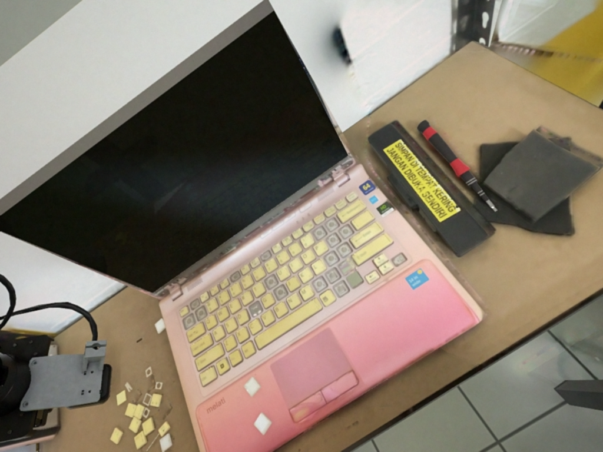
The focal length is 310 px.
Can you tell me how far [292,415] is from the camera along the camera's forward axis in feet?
1.09

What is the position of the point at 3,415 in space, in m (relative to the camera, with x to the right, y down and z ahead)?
(-0.304, 0.193, 0.317)

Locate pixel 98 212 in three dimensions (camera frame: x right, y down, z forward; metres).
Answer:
(-0.205, -0.013, 0.314)

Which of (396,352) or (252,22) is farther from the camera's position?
(396,352)

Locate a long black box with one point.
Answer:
[413, 175]

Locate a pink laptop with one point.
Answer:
(234, 269)

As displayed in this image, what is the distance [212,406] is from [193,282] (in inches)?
6.27

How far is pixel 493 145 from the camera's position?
1.271 feet

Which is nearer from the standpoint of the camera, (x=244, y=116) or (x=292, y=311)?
(x=244, y=116)

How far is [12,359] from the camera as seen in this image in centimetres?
31.8

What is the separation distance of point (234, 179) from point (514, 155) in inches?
12.74

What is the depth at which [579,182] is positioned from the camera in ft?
1.06

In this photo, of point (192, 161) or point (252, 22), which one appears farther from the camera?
point (192, 161)

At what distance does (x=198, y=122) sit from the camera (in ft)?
0.96

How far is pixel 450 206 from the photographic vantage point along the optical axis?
35.8 centimetres

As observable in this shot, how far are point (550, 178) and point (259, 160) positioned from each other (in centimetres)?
31.8

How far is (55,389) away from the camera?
329 millimetres

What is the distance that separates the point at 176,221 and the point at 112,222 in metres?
0.06

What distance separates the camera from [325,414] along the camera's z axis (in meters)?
0.32
